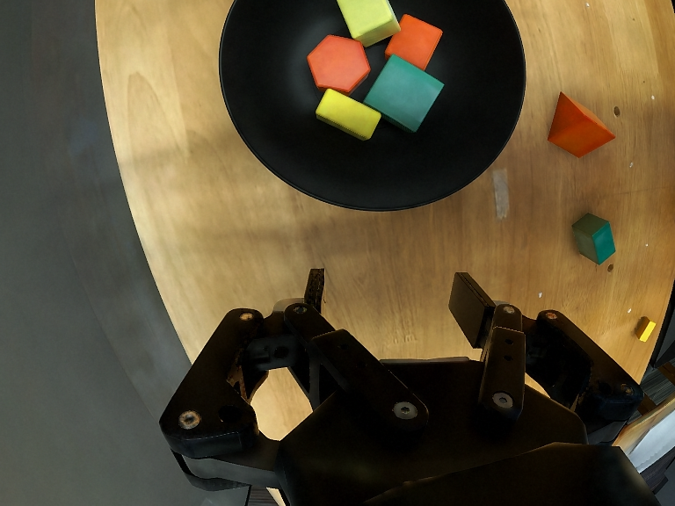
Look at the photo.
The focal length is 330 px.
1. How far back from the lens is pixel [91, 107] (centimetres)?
46.4 cm
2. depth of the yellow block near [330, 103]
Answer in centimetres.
18.4 cm
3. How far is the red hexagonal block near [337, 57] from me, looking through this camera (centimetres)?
17.5 cm
